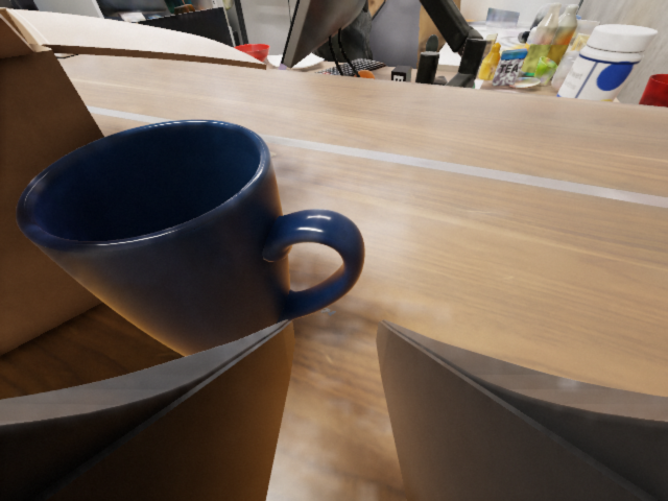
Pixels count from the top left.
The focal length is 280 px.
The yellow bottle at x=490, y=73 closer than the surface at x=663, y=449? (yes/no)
no
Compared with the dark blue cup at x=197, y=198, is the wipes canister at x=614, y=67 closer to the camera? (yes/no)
no
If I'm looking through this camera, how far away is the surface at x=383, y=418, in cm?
approximately 14 centimeters
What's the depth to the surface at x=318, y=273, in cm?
approximately 20 centimeters
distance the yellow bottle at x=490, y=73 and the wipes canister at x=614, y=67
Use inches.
approximately 18 inches
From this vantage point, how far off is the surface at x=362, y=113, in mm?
approximately 394 millimeters
